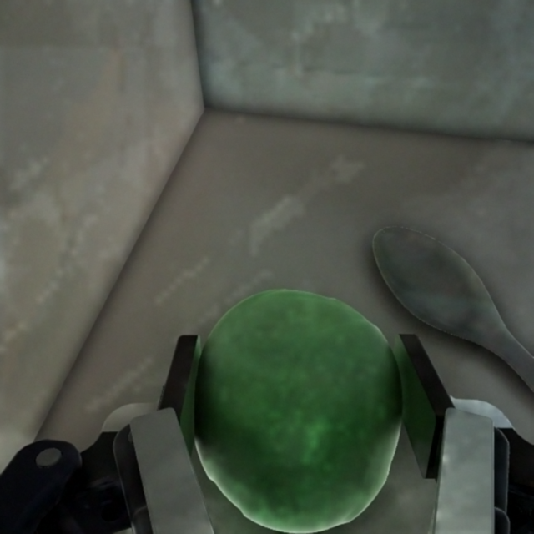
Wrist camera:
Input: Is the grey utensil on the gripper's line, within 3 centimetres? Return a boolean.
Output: False
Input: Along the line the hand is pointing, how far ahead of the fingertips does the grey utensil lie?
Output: Looks like 5 centimetres.
